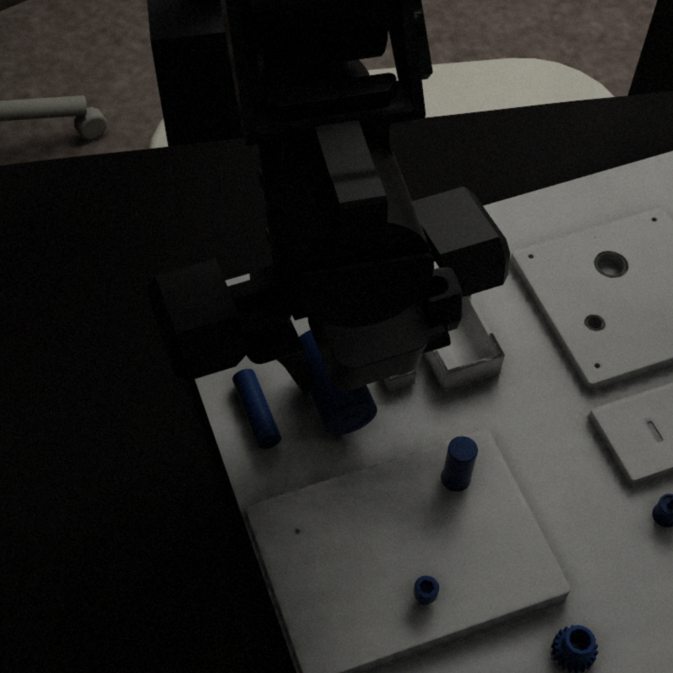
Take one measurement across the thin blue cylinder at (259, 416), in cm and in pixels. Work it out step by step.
Real size ≈ 5.2 cm
Edge pixels: (240, 369), (272, 447)
Apparent size = √((272 − 240)² + (447 − 369)²) = 84 px
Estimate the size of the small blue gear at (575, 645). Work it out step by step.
Real size ≈ 2.5 cm
Edge pixels: (564, 669), (585, 627)
Apparent size = √((585 − 564)² + (669 − 627)²) = 47 px
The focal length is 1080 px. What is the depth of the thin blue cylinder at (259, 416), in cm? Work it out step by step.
Depth = focal length × real size ÷ apparent size = 1080 × 5.2 ÷ 84 = 66.9 cm
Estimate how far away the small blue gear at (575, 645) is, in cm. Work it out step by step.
Depth = focal length × real size ÷ apparent size = 1080 × 2.5 ÷ 47 = 57.4 cm
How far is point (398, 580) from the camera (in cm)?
58.3
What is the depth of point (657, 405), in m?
0.643
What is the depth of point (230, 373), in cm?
67.8
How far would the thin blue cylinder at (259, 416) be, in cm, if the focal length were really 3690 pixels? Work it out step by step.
Depth = focal length × real size ÷ apparent size = 3690 × 5.2 ÷ 84 = 228.4 cm
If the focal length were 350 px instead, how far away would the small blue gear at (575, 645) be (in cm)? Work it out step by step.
Depth = focal length × real size ÷ apparent size = 350 × 2.5 ÷ 47 = 18.6 cm
